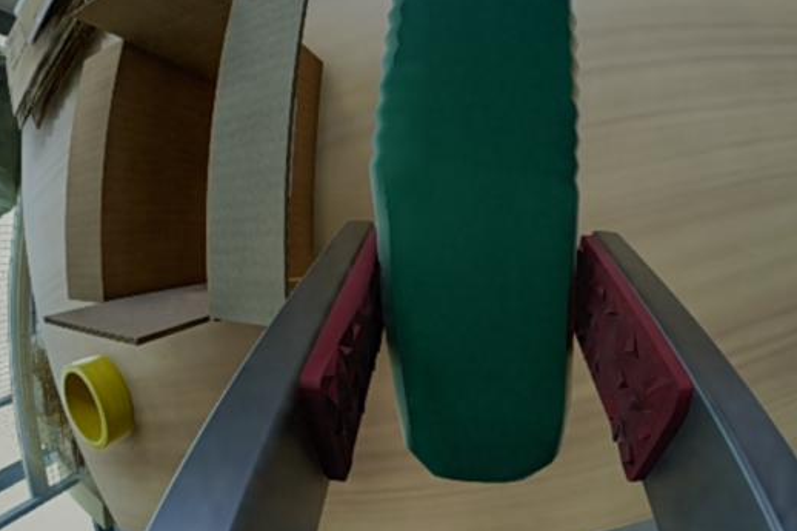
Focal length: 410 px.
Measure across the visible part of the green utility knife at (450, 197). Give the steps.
Physical size ≈ 3.0 cm
Edge pixels: (372, 194), (579, 203)
Apparent size = √((579 − 372)² + (203 − 194)²) = 207 px
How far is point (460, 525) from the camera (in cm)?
27.4
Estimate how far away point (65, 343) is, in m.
0.317
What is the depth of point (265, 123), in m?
0.141
